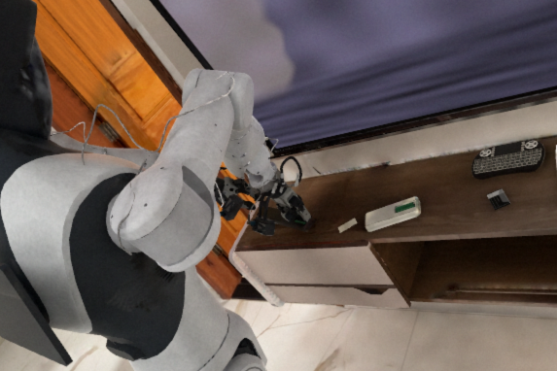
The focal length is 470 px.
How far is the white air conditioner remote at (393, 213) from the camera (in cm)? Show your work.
Physical span ≈ 13.7 cm
Endpoints: (364, 223), (419, 205)
Apparent span = √((419 − 364)² + (223 − 205)²) = 58 px
Depth = focal length × physical span ÷ apparent span = 470 × 13.7 ÷ 58 = 111.0 cm
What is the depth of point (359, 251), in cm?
115.4
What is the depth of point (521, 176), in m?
1.001
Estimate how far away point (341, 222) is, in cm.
123.2
